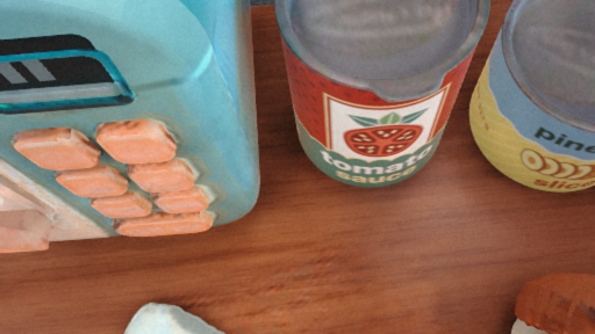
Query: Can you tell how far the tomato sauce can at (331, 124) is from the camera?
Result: Looks like 18.6 cm.
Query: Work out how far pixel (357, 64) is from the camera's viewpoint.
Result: It's about 16.6 cm away.
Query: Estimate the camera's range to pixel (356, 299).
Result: It's 21.6 cm away.
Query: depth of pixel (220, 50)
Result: Somewhere near 13.8 cm.
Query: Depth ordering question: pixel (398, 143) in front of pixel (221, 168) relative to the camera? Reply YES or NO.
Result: NO
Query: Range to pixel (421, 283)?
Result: Roughly 21.6 cm.
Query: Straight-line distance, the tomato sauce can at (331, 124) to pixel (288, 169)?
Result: Just about 5.6 cm.
